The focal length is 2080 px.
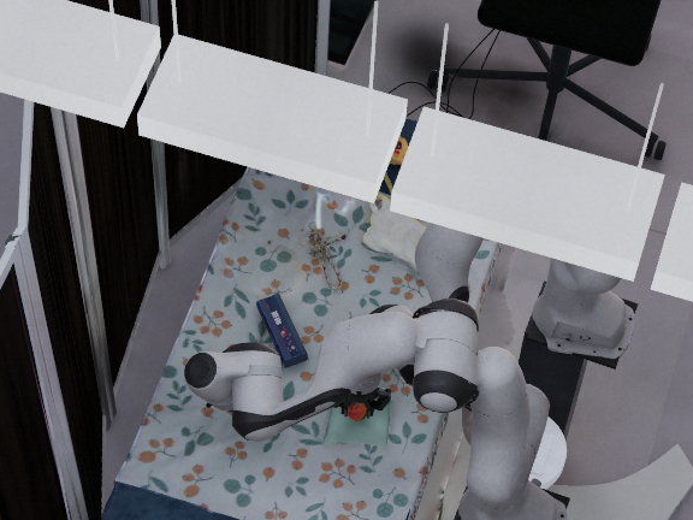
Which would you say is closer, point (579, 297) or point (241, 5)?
point (579, 297)

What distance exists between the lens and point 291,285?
4587 millimetres

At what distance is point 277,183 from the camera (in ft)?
15.492

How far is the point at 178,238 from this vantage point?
542.0 cm

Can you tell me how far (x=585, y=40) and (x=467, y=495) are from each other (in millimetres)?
1492

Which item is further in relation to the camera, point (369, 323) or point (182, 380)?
point (182, 380)

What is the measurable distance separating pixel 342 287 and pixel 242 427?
754mm

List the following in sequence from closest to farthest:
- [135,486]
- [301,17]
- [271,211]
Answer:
[135,486] → [271,211] → [301,17]

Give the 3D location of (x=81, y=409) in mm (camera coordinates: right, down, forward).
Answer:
(-577, 326, 4514)

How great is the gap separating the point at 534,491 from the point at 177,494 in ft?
2.434

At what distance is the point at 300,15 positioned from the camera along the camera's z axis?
513.5 centimetres

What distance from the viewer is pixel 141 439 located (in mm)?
4387

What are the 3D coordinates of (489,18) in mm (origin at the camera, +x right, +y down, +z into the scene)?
(365, -618, 5315)

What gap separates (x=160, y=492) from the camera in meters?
4.327

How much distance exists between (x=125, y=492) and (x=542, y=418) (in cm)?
90.8

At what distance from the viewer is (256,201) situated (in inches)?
184.88

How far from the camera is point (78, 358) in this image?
448.8 cm
